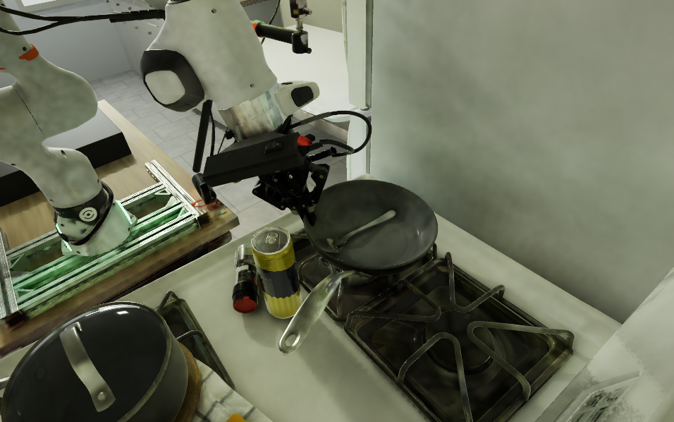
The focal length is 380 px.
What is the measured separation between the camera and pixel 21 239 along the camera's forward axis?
1012 mm

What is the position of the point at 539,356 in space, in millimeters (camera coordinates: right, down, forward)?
(270, 196, 540)

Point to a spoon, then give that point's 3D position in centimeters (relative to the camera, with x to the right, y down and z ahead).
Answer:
(328, 247), at (-1.7, 5.7, 60.1)

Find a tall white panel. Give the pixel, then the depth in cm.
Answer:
(354,42), 76.5 cm

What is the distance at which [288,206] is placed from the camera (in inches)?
23.75

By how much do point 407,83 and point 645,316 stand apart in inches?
19.23

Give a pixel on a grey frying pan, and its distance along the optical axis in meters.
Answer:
(417, 224), 0.643 meters

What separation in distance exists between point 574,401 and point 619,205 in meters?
0.32

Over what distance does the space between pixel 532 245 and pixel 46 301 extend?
3.298 feet

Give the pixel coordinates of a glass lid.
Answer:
(52, 410)

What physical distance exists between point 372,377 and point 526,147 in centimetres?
39.1

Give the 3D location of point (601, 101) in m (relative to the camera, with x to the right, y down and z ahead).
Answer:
(0.309, -0.128, 0.484)

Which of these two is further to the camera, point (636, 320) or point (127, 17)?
point (127, 17)

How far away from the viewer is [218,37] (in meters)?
0.42

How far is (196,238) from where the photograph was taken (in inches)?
39.06

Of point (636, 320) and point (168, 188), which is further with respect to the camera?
point (168, 188)

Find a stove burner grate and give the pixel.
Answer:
(543, 329)

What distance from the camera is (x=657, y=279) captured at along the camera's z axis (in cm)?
52.2

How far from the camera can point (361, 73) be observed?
786 millimetres

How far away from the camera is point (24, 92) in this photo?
26.30 inches

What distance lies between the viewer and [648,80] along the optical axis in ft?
1.45

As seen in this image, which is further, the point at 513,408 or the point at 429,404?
the point at 429,404
